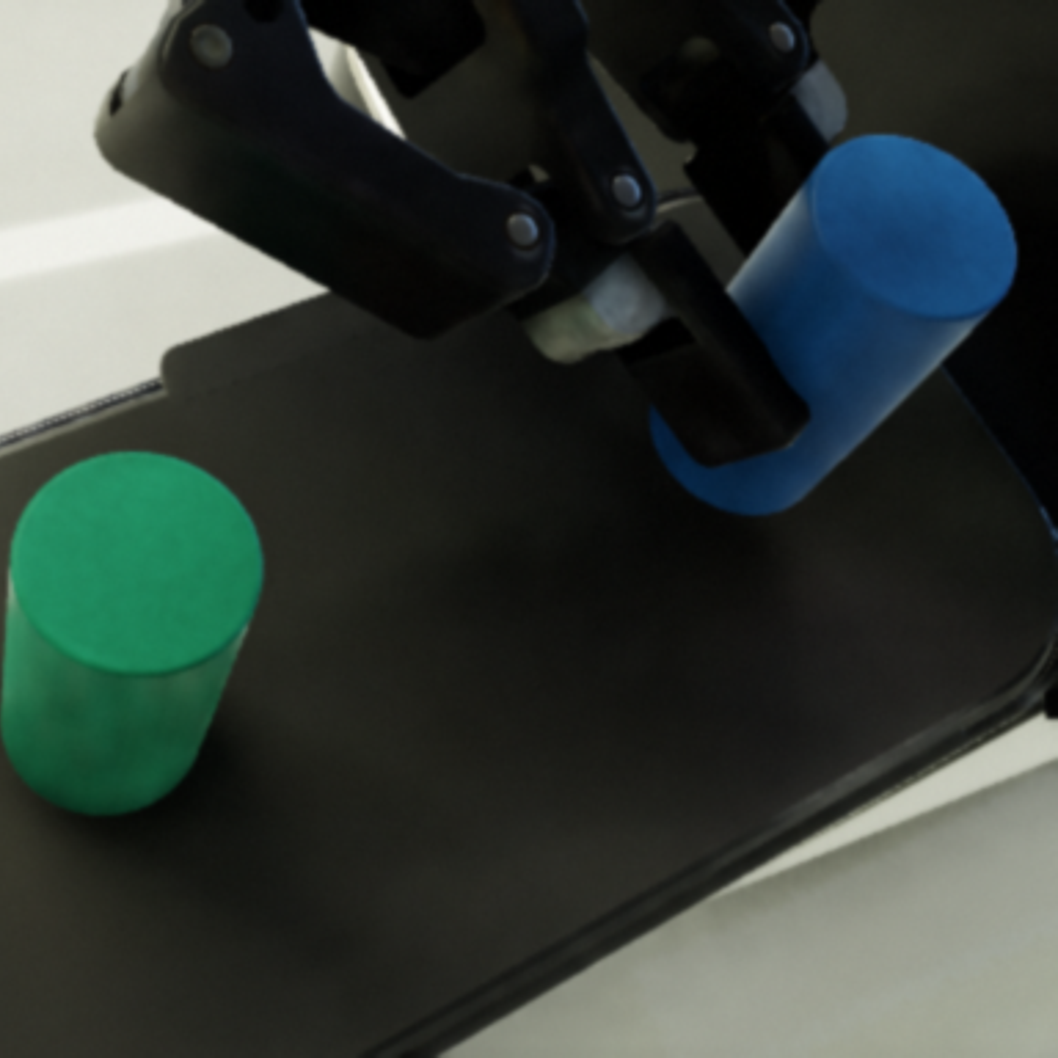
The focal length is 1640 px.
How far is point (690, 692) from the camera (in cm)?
27.5
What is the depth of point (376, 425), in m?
0.28
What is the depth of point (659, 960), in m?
0.48
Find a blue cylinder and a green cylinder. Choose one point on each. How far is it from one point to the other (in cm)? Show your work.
Blue cylinder: pixel (838, 276), depth ≈ 22.0 cm
Green cylinder: pixel (103, 717), depth ≈ 20.5 cm
Offset in the image plane ≈ 11.3 cm
Depth offset = 22.0 - 20.5 = 1.5 cm
Distance = √(offset in the image plane² + depth offset²) = √(11.3² + 1.5²) = 11.4 cm
